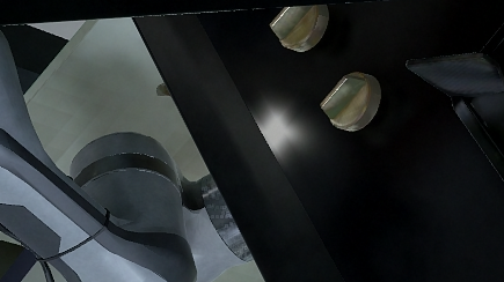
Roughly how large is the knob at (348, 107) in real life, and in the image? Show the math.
Real size ≈ 4.4 cm
Opposite edges: (333, 125), (375, 77)
Size in the image = √((375 − 333)² + (125 − 77)²) = 64 px
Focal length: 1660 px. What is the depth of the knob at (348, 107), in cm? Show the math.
Distance = focal length × real size ÷ size in the image = 1660 × 4.4 ÷ 64 = 114.1 cm
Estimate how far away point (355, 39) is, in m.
1.190
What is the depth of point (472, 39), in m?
1.108
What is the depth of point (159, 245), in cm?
136.4
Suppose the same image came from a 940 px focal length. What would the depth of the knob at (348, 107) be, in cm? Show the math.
Distance = focal length × real size ÷ size in the image = 940 × 4.4 ÷ 64 = 64.6 cm
